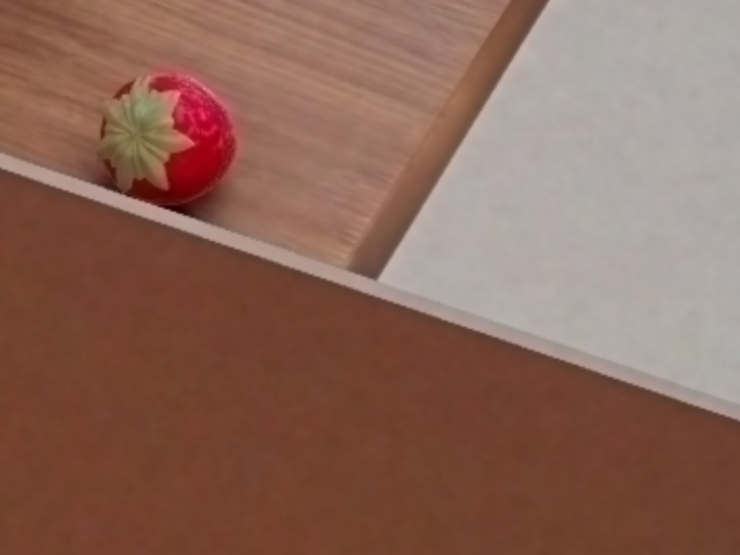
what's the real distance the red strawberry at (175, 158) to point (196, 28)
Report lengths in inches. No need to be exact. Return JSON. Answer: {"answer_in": 4}
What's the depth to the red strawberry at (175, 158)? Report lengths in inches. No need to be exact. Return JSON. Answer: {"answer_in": 30}
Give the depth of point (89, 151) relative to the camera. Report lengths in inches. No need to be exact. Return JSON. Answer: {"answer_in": 31}
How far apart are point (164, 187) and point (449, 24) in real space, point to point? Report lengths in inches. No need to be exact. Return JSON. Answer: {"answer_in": 6}
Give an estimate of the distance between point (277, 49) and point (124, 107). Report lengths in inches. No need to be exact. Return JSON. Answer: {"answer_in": 4}
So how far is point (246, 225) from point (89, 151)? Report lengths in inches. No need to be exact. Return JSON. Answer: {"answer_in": 2}
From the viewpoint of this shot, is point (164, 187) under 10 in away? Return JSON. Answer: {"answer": false}
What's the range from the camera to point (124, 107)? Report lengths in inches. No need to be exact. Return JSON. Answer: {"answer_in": 30}
